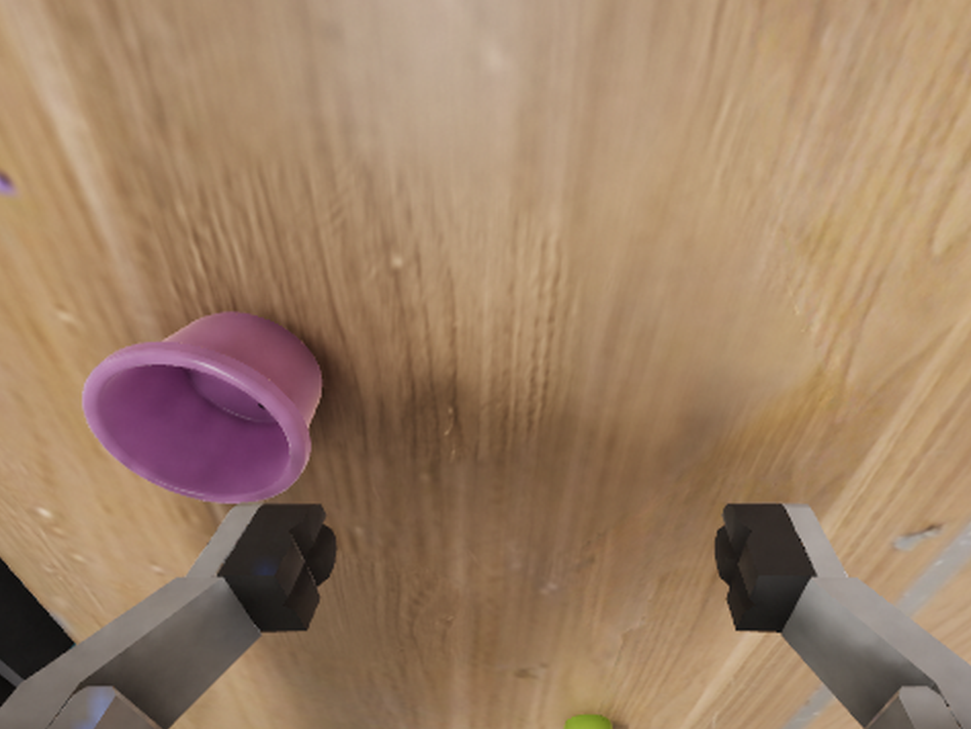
Question: How far is it, along the gripper's heading, from the fingertips to the purple cup at pixel [193, 396]? A rough figure will do.
Answer: Roughly 7 cm.

Question: Side offset from my fingertips to the purple cup at pixel [193, 396]? A rough figure will do.
Answer: I'd say 12 cm to the left.

Question: Please report the left/right offset of the surface at [289, 644] from the gripper. A rough figure will do.
Answer: 15 cm to the left, approximately.

Question: Question for the scene: gripper goes 4 cm ahead in its facing direction — is the surface at [289, 644] still beyond it? (Y/N)
Answer: Y.

Question: By how much should the gripper move forward to bring its tips level with the surface at [367, 293]? A rough figure will do.
Answer: The surface at [367, 293] is 8 cm ahead.

Question: How far across, left or right, is the surface at [367, 293] from the jaws? A rough figure will do.
Answer: It's 5 cm to the left.

